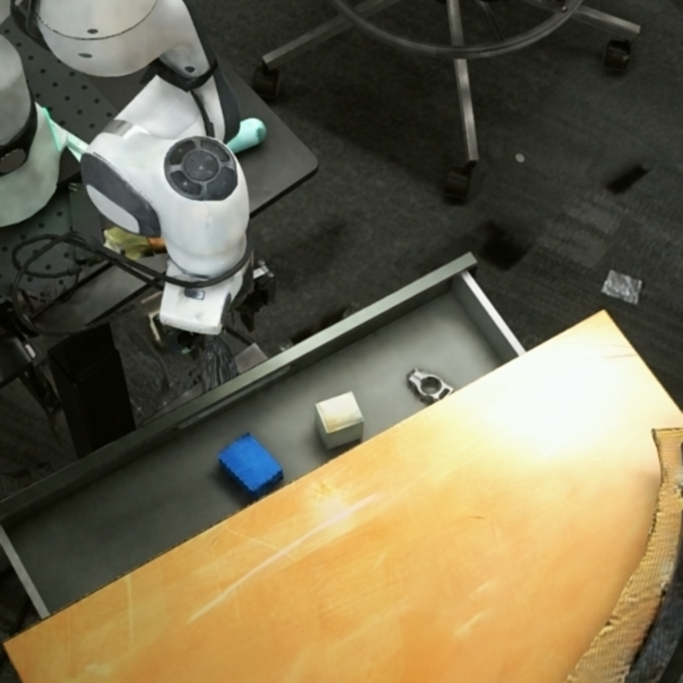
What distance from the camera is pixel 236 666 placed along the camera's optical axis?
1.563m

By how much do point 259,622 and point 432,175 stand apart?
140.4cm

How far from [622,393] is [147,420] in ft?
3.472

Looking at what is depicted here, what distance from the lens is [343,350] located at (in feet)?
6.382

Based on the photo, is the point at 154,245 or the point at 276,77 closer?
the point at 154,245

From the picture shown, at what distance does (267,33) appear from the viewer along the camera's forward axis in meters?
2.972

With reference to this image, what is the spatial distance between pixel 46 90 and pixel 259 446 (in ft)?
1.724

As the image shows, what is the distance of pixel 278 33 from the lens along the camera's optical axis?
2973mm

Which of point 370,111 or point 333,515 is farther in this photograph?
point 370,111

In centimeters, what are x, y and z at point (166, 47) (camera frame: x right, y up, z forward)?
(-15.6, 26.3, 146.6)

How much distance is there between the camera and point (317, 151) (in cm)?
286.3

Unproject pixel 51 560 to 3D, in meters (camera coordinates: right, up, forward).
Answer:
(-0.323, -0.244, 1.820)

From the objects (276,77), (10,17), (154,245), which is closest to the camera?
(154,245)

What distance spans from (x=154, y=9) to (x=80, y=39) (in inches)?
2.73

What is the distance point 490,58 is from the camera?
2962mm

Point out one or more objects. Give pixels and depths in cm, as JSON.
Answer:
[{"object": "white block", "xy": [336, 428], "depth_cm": 184.7}, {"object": "silver clamp", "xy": [415, 380], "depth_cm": 191.8}, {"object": "blue block", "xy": [244, 466], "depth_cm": 184.3}, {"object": "wheeled chair", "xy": [619, 58], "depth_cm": 291.5}]

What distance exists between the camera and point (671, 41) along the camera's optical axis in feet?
9.813

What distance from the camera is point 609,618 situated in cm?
153.7
